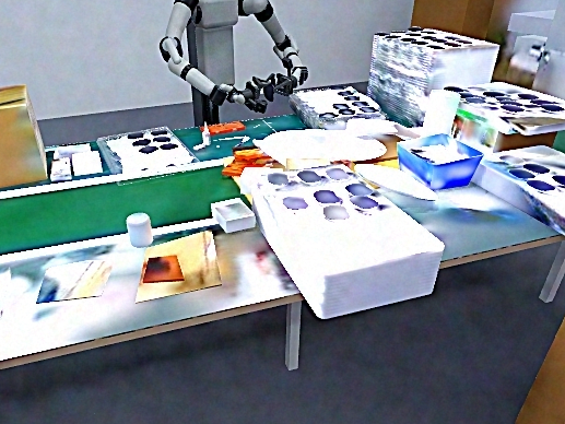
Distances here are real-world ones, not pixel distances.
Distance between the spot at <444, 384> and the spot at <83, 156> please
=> Roughly 1.70 m.
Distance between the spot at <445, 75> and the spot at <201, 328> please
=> Roughly 1.52 m.
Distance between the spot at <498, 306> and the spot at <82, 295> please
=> Roughly 1.95 m.
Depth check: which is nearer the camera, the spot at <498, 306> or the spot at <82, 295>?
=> The spot at <82, 295>.
